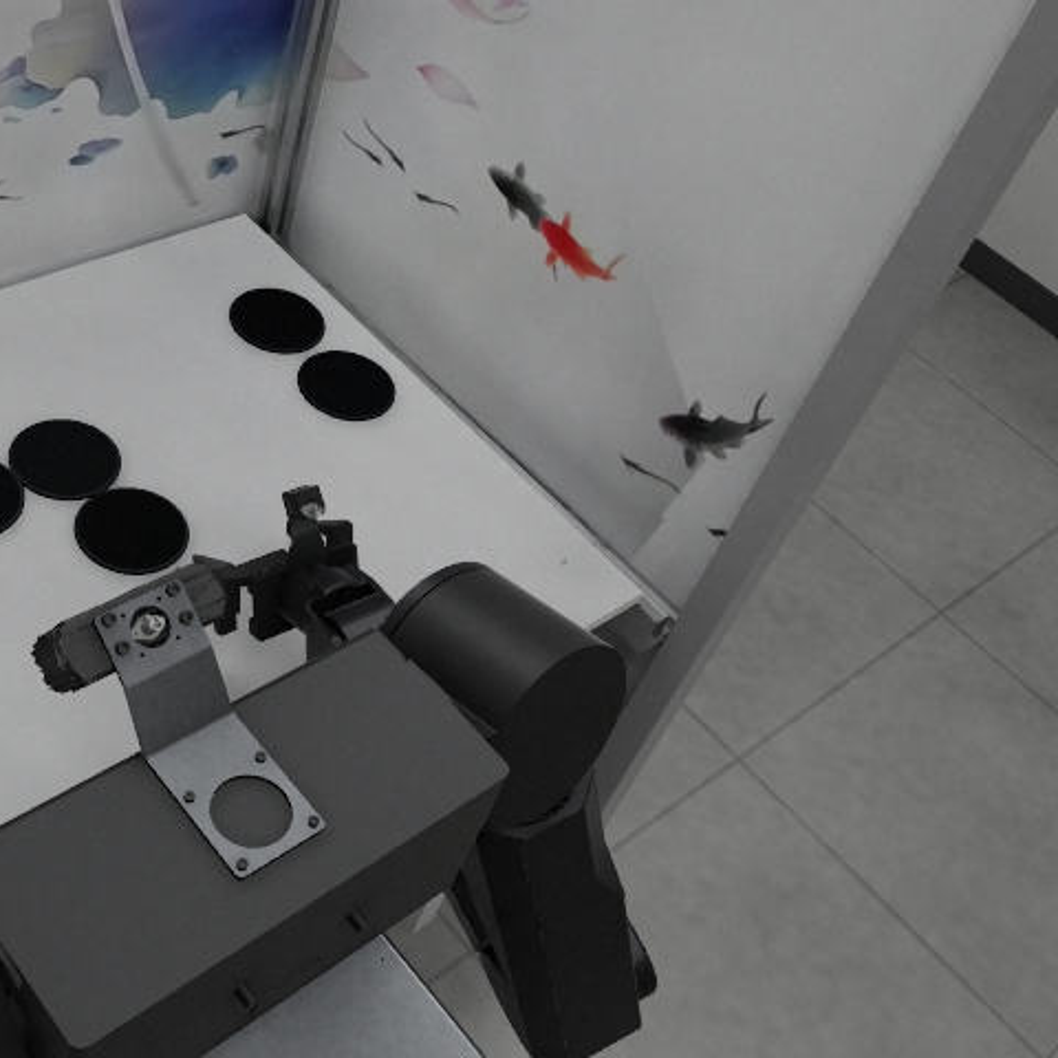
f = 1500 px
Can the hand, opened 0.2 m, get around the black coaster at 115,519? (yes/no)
yes
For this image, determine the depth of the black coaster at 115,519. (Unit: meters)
approx. 1.48 m
